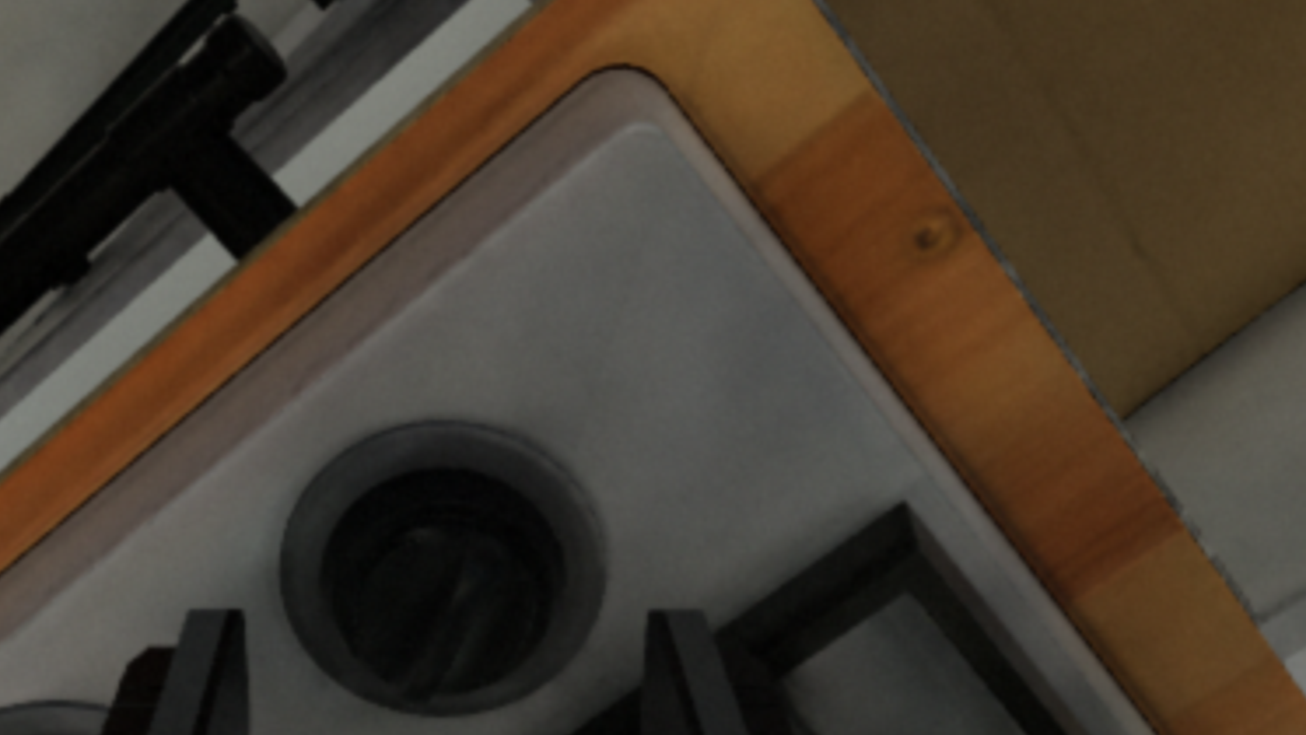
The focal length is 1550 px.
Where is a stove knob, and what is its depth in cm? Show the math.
Position in the image: (397, 561)
Endpoints: (360, 661), (524, 497)
Apparent size = sqrt((524 - 360)^2 + (661 - 497)^2) = 232 px
Real size: about 3.4 cm
Depth = focal length * real size / apparent size = 1550 * 3.4 / 232 = 22.7 cm
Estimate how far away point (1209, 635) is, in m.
0.256
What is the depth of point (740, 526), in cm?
23.1
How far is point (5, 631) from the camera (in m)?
0.240
